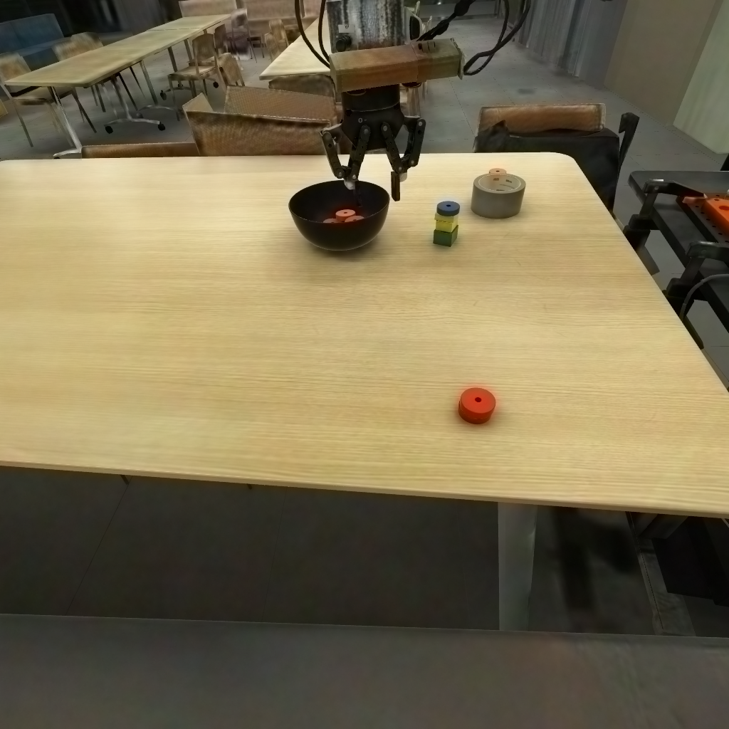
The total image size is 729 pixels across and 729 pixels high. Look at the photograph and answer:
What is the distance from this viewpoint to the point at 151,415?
487 mm

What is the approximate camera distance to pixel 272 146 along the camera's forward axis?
1069 mm

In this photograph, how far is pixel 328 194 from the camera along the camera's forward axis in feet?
2.59

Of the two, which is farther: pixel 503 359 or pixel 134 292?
pixel 134 292

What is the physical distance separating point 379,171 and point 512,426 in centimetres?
74.4

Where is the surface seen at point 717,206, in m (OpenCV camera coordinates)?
(0.589, -0.265, 0.715)

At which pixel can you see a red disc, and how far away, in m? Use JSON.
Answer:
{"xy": [473, 404], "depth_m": 0.450}

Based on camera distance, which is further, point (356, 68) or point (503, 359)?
point (503, 359)

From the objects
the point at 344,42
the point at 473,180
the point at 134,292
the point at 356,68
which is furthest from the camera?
the point at 473,180

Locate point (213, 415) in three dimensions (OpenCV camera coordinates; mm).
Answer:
(-171, 57, 483)

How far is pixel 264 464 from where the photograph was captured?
433 mm

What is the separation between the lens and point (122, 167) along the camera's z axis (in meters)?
1.08

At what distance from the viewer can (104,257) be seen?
75.5 centimetres

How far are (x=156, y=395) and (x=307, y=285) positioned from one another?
270 millimetres

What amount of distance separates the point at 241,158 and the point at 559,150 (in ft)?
2.88

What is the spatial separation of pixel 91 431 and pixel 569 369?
55.0 centimetres

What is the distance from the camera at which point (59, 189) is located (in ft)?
3.28

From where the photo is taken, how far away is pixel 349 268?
2.262 feet
